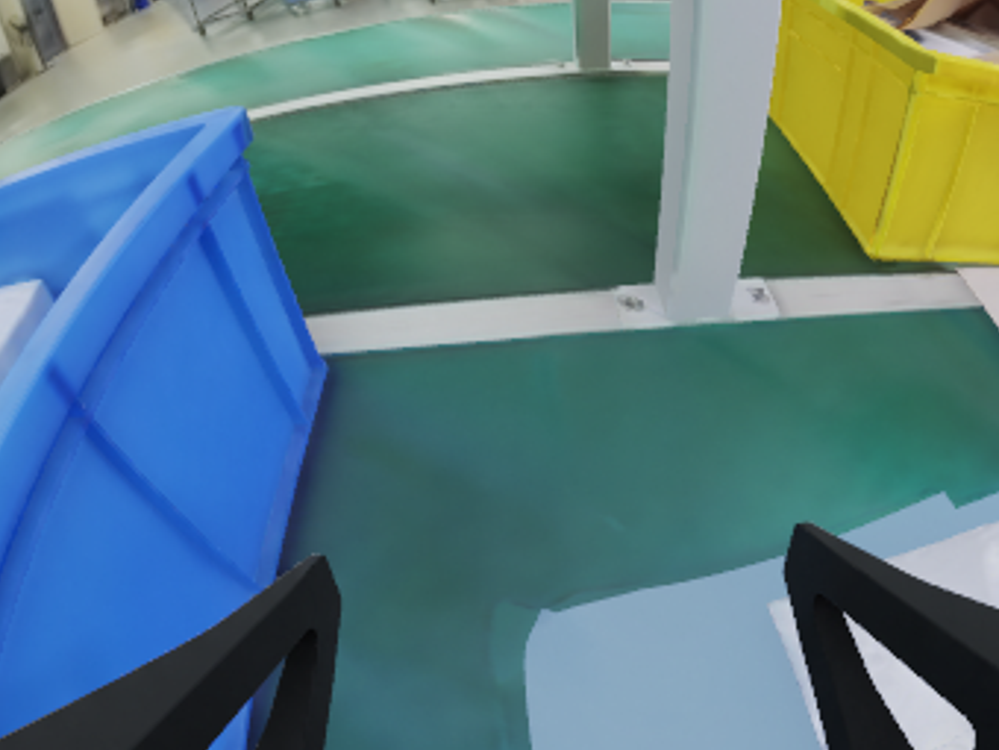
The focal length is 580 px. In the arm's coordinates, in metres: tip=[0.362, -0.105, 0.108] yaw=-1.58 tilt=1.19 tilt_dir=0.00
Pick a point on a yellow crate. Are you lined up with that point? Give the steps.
Yellow crate: at (912, 122)
Going straight down, the gripper lands at: (568, 689)
Error right in the image ≈ 0.253 m
Error up in the image ≈ 0.266 m
Image right, in the arm's axes = (cos(yaw), sin(yaw)) = (cos(-1.58), sin(-1.58)) = (-0.009, -1.000)
Image up, in the arm's axes = (-sin(yaw), cos(yaw)) = (1.000, -0.009)
Move = error right * image right + error up * image up = 0.253 * (-0.009, -1.000) + 0.266 * (1.000, -0.009) = (0.264, -0.255) m
Goal = tip + move = (0.362, -0.105) + (0.264, -0.255) = (0.626, -0.360) m
Length of the move = sqrt(0.264^2 + (-0.255)^2) = 0.367 m
Lined up (within 0.02 m)? 0.367 >= 0.02, so no
